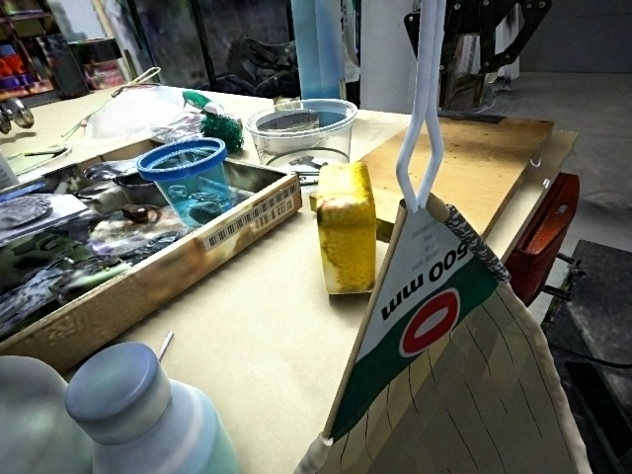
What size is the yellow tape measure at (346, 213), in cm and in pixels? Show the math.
Physical size ≈ 8.4 cm
Opposite edges: (343, 164), (351, 293)
Apparent size = √((351 − 343)² + (293 − 164)²) = 129 px
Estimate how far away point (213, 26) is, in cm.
159.5
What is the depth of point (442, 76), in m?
0.38
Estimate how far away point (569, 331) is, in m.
1.17
